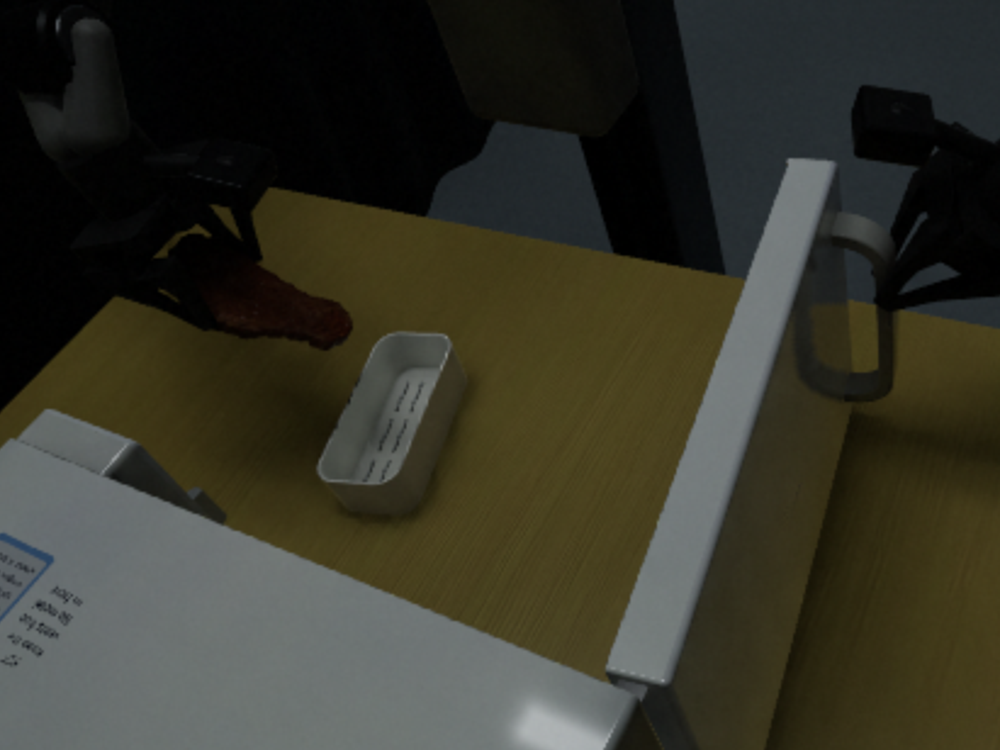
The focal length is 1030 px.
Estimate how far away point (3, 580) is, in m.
0.535
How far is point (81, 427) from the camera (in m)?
0.604
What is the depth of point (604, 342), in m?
0.915
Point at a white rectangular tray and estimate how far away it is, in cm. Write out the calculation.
Position in the image: (400, 422)
Edges: (354, 511), (440, 333)
Span in pixels = √((440 - 354)² + (511 - 333)²) = 198 px
Real span ≈ 16.8 cm
Depth = focal length · real span / span in pixels = 1030 · 16.8 / 198 = 87.4 cm
